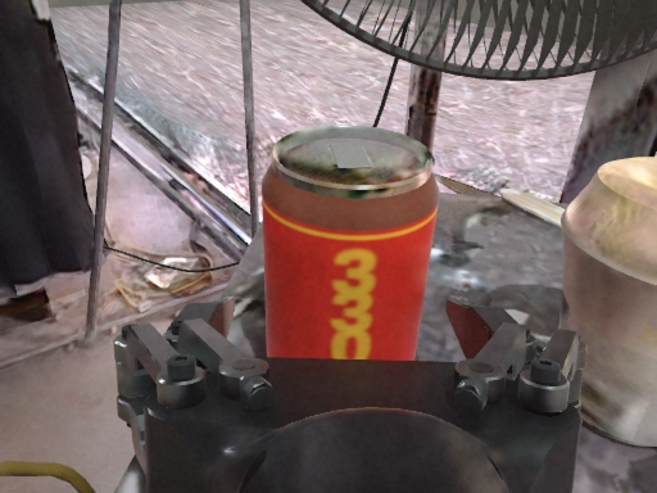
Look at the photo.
[request] Could you figure out which of the red can at pixel column 362, row 230 and the spot at pixel column 245, row 442 is farther away?
[reply] The red can at pixel column 362, row 230.
[request] Which is more close to camera, the spot at pixel column 134, row 399 or the spot at pixel column 596, row 383?
[reply] The spot at pixel column 134, row 399.
[request] What's the distance to the spot at pixel column 651, row 211 from the camera position? Roughly is fine.
[reply] 7 in.
[request] How far back from the lens is the spot at pixel column 530, row 292? Roughly is fine.
[reply] 12 in.
[request] As seen in the photo, which lies farther from the camera: the spot at pixel column 368, row 249 or the spot at pixel column 168, row 435?
[reply] The spot at pixel column 368, row 249.
[request] How distant is the red can at pixel column 362, row 230 from the spot at pixel column 245, row 442? Roughly is fine.
[reply] 4 in.
